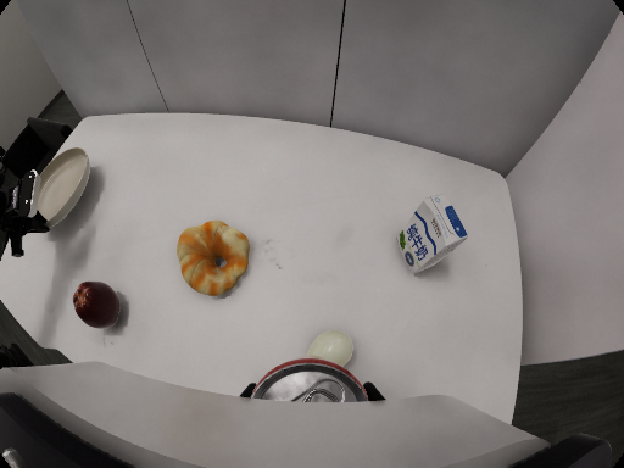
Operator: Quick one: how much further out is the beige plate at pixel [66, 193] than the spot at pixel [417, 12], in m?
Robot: approx. 0.134 m
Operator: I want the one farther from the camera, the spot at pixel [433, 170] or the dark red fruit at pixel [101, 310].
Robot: the spot at pixel [433, 170]
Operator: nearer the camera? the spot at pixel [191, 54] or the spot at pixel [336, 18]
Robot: the spot at pixel [336, 18]
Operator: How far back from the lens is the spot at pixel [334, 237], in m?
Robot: approx. 0.388 m
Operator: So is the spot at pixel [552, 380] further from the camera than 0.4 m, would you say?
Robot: yes
